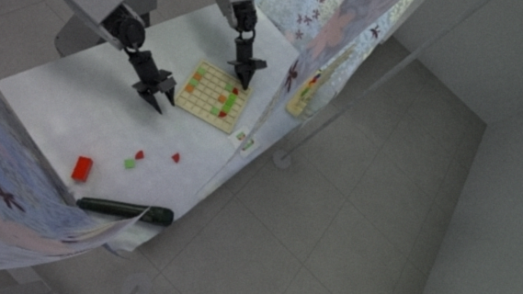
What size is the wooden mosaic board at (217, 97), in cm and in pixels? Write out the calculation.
True size ≈ 21.6 cm
Opposite edges: (186, 80), (241, 111)
Size in the image = √((241 − 186)² + (111 − 80)²) = 63 px
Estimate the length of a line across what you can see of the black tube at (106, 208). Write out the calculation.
True size ≈ 19.2 cm
Opposite edges: (76, 204), (153, 215)
Size in the image = √((153 − 76)² + (215 − 204)²) = 78 px
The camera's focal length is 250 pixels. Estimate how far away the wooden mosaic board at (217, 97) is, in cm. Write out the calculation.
Distance = focal length × true size ÷ size in the image = 250 × 21.6 ÷ 63 = 85.7 cm
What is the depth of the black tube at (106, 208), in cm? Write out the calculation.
Distance = focal length × true size ÷ size in the image = 250 × 19.2 ÷ 78 = 61.5 cm
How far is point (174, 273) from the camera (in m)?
1.320
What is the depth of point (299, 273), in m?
1.513
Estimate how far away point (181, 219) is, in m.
1.424
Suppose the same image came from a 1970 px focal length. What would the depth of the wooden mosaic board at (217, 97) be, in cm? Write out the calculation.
Distance = focal length × true size ÷ size in the image = 1970 × 21.6 ÷ 63 = 675.4 cm
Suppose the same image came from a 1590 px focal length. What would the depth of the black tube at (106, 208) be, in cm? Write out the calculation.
Distance = focal length × true size ÷ size in the image = 1590 × 19.2 ÷ 78 = 391.4 cm
